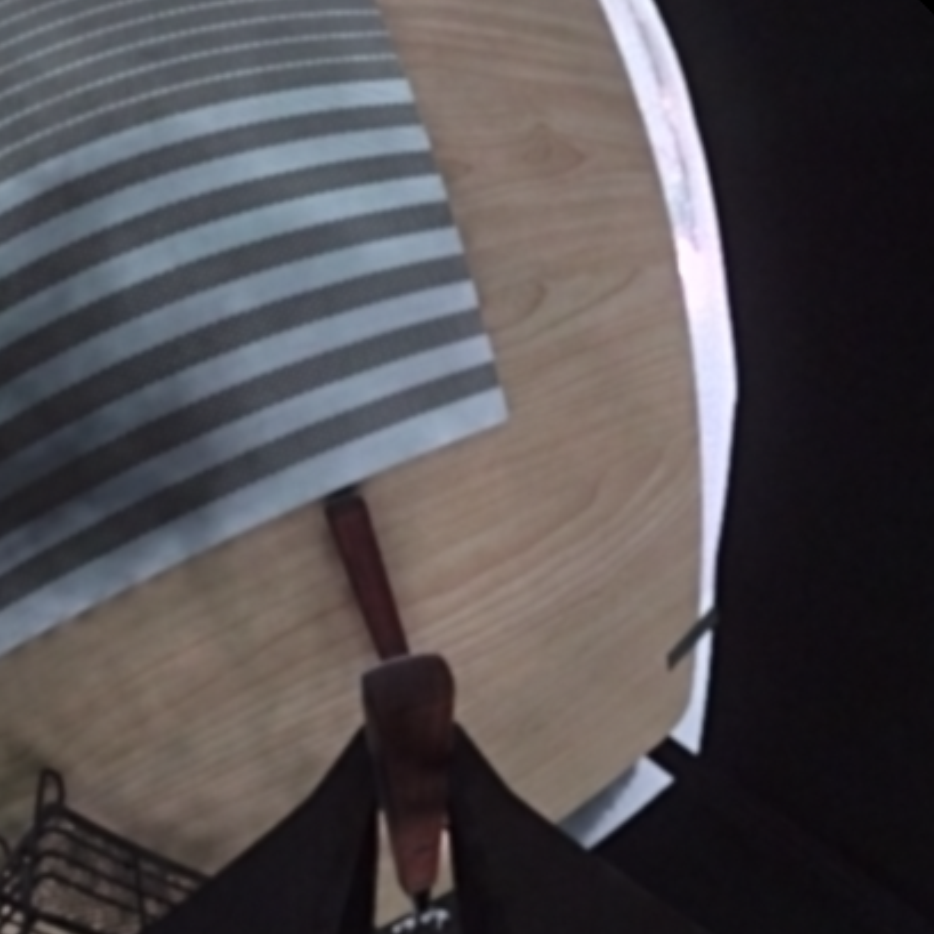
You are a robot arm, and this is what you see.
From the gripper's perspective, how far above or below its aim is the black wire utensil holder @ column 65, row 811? down by 2.6 inches
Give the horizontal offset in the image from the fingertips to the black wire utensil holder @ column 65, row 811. left by 5.1 inches
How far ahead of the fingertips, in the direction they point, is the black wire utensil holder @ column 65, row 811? 0.6 inches
